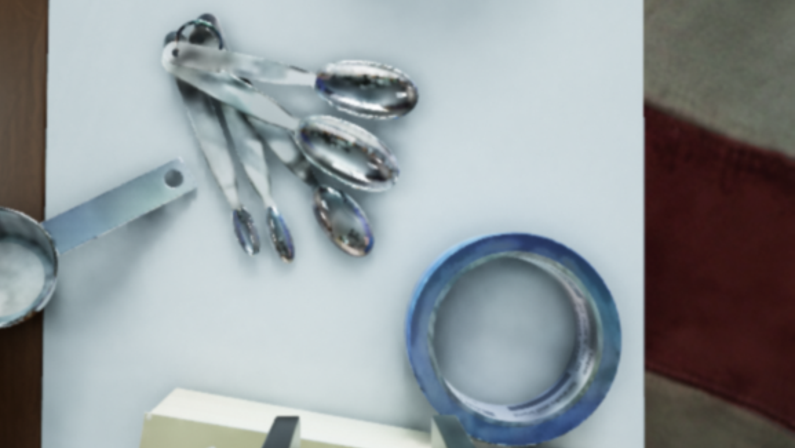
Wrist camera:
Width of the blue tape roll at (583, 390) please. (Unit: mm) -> 96 millimetres.
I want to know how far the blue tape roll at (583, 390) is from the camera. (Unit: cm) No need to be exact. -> 23 centimetres.
